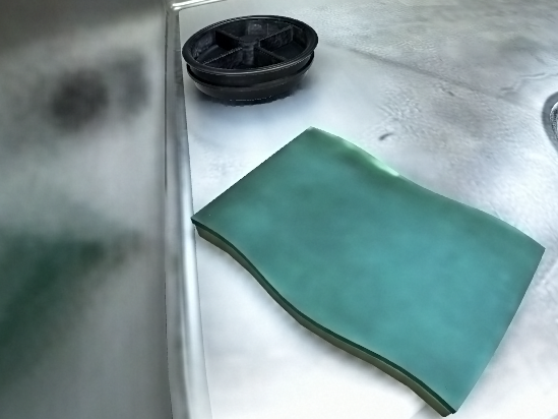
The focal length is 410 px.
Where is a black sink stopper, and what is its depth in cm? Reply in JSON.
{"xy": [257, 45], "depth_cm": 23.5}
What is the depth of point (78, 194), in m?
0.09
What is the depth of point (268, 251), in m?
0.14
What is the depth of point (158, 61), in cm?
23.3
